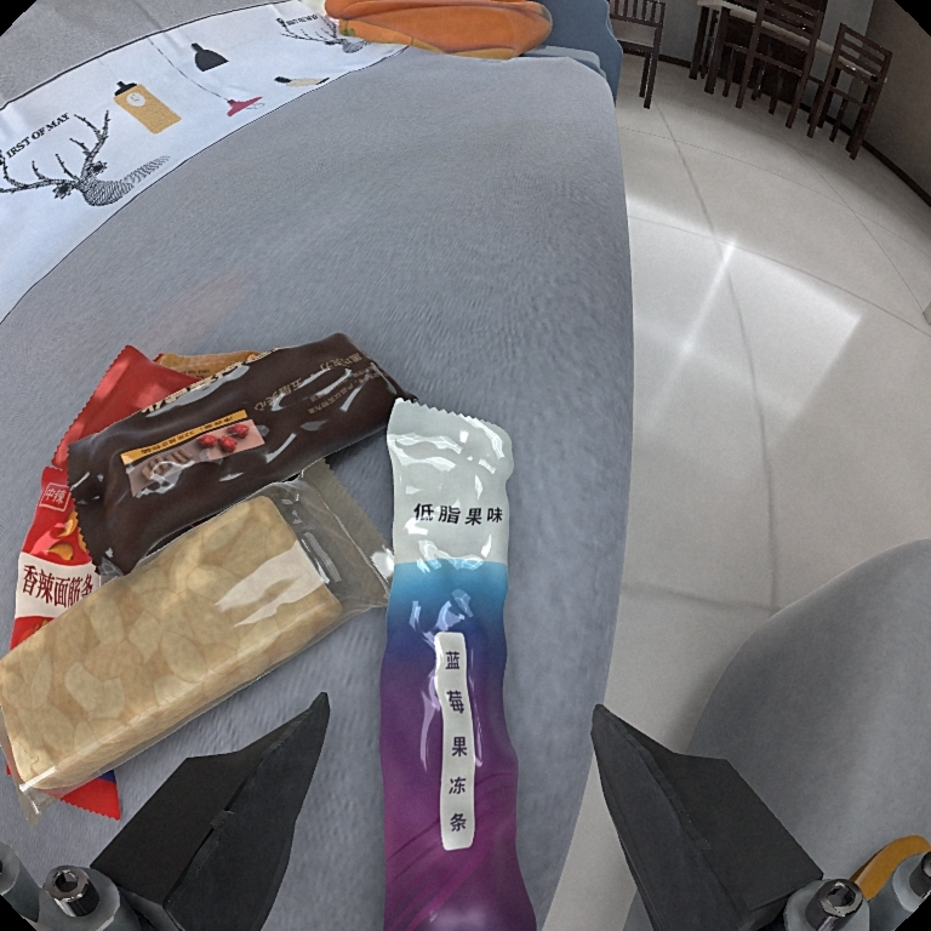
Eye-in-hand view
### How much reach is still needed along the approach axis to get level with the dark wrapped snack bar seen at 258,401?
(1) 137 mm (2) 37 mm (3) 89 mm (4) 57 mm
2

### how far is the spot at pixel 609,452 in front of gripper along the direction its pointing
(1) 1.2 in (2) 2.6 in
2

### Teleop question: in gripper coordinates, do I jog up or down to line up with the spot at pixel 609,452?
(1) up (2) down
1

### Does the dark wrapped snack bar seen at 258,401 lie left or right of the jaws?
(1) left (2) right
1

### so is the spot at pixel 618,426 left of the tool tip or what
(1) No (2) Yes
1

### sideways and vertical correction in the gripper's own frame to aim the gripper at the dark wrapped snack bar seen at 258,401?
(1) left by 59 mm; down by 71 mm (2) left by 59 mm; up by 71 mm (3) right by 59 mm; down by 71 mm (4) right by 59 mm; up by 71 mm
2

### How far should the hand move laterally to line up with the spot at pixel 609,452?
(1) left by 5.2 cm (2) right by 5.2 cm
2

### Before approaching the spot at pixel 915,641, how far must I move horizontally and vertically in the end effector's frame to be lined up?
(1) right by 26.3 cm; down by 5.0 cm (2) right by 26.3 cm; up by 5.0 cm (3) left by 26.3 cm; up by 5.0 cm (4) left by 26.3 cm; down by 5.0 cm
1

